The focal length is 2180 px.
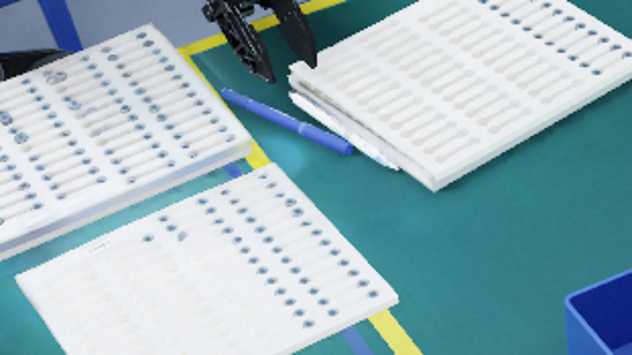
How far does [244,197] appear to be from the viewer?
6.053 feet

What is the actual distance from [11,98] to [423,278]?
0.456 metres

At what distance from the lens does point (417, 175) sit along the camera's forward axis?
183.2 centimetres

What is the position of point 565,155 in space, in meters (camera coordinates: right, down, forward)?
(0.211, -0.019, 1.839)

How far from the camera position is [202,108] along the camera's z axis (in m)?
1.924

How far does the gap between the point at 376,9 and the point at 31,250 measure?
424mm

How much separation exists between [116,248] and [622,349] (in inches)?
17.09

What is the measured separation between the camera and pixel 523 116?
1859 millimetres

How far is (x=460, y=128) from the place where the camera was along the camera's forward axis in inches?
73.08

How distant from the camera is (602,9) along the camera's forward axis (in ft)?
6.554

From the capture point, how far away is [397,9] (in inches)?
80.24

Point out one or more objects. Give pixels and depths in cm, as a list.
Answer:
- blue pen (326,138): 188.0 cm
- white slotted tray (214,327): 171.6 cm

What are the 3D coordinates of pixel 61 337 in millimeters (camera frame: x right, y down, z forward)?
(-200, 127, 1731)

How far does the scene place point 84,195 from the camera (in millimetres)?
1850
